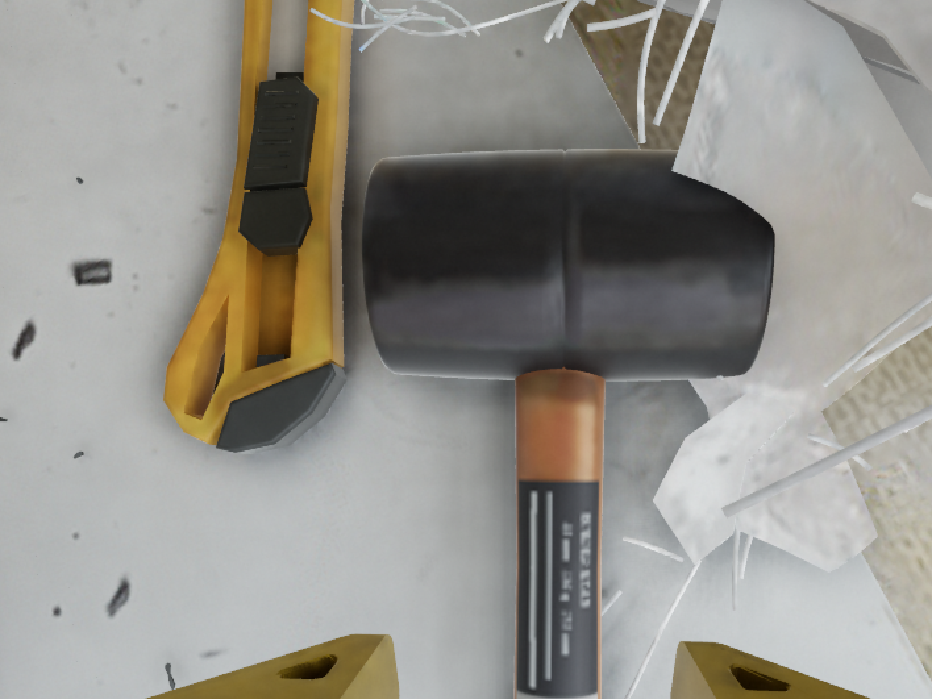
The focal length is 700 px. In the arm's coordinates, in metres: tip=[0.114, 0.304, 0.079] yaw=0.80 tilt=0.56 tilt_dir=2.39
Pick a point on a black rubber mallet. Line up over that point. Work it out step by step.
Black rubber mallet: pixel (532, 253)
Going straight down, the gripper lands at: (542, 612)
Error right in the image ≈ -0.002 m
Error up in the image ≈ 0.065 m
Image right, in the arm's axes = (cos(yaw), sin(yaw)) = (cos(0.80), sin(0.80)) = (0.697, 0.717)
Image up, in the arm's axes = (-sin(yaw), cos(yaw)) = (-0.717, 0.697)
Move = error right × image right + error up × image up = -0.002 × (0.697, 0.717) + 0.065 × (-0.717, 0.697) = (-0.048, 0.044) m
Goal = tip + move = (0.114, 0.304) + (-0.048, 0.044) = (0.066, 0.348) m
Length of the move = √((-0.048)² + 0.044²) = 0.065 m
Lined up before the move (within 0.02 m)? 0.065 ≥ 0.02, so no
